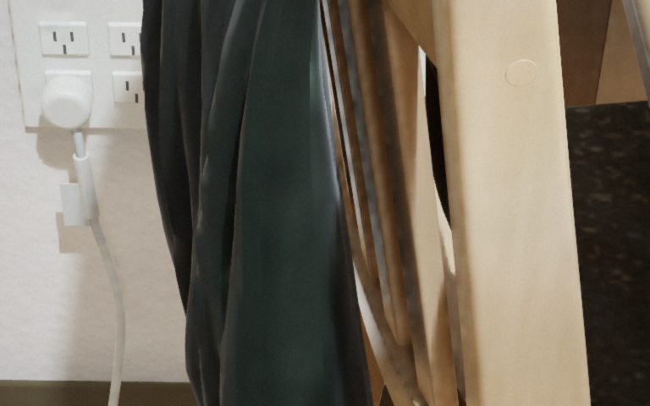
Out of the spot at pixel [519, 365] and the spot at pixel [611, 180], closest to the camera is the spot at pixel [519, 365].
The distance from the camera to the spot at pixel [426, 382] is 710 millimeters.
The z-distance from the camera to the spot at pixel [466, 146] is 478 millimeters.
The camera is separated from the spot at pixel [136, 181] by 1202 millimeters.
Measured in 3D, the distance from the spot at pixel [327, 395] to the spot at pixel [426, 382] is 92 millimeters.
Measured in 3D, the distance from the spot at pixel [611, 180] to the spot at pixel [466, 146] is 515 millimeters.
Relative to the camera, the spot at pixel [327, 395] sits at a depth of 629 millimeters.
